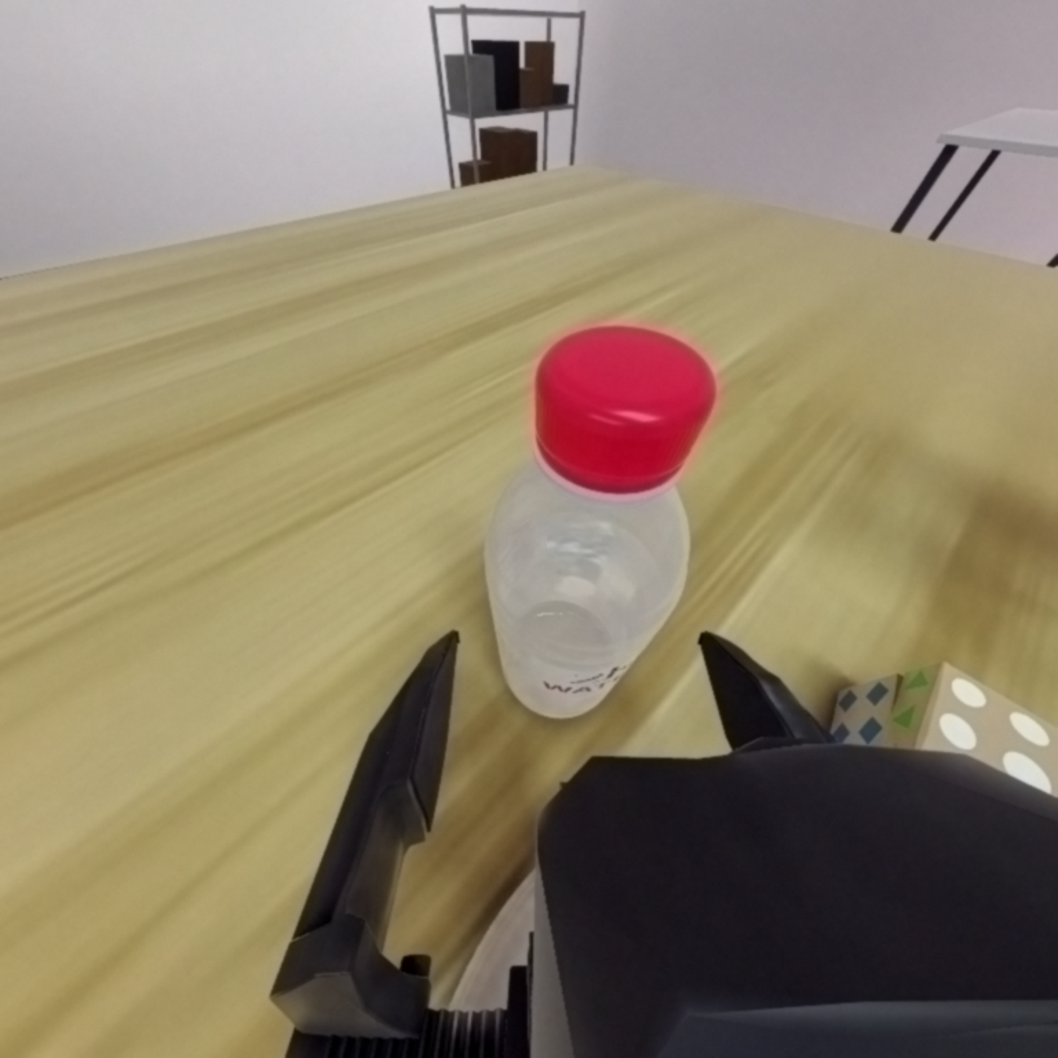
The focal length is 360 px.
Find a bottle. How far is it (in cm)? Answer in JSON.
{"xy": [550, 612], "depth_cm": 8.5}
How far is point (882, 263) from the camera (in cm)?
54.6
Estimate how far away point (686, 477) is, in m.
0.279
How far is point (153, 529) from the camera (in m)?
0.246
